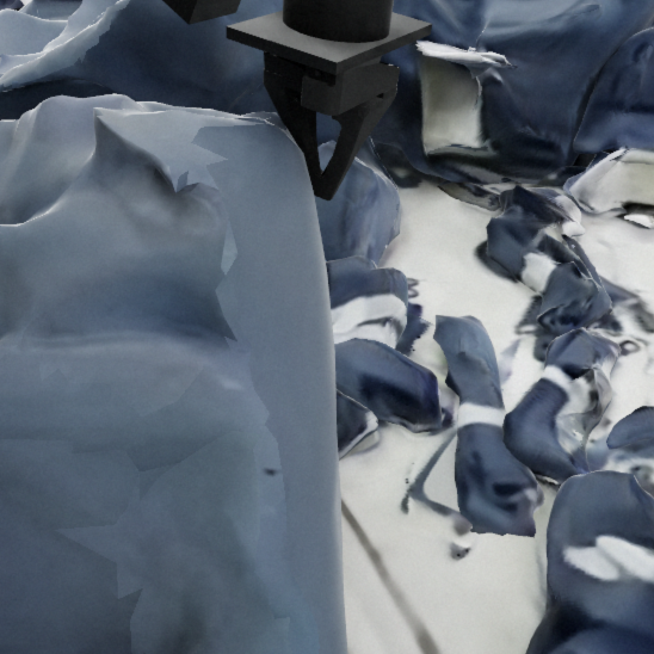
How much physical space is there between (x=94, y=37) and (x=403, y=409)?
0.365 m

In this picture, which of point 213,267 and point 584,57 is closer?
point 213,267

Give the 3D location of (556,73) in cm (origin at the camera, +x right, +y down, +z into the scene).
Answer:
(27.4, -30.2, 84.6)

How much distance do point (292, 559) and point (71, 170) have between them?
0.203 meters

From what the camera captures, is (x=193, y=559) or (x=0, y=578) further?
(x=0, y=578)

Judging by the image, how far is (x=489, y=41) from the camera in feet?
2.614

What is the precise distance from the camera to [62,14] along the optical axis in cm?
105.8

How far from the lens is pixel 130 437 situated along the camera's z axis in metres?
0.298

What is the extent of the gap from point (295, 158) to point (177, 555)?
21.4 cm

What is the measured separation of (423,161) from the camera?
903 millimetres

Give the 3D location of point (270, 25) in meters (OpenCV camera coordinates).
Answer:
(-0.028, -0.153, 0.372)

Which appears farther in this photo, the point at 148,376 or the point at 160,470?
the point at 160,470

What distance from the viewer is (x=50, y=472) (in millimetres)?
311

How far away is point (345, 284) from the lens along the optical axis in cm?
64.5

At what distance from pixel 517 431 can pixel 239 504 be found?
0.307 meters

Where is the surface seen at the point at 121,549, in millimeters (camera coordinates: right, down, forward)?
(-97, 105, 345)

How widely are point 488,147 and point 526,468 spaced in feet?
1.527

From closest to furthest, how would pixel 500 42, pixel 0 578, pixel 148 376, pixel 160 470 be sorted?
pixel 148 376 < pixel 160 470 < pixel 0 578 < pixel 500 42

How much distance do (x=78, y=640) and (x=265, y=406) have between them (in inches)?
7.28

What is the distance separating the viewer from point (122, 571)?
356 millimetres

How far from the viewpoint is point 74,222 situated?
31.6cm

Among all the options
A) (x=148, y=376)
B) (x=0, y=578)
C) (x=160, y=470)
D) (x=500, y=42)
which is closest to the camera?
(x=148, y=376)

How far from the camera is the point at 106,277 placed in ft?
0.984
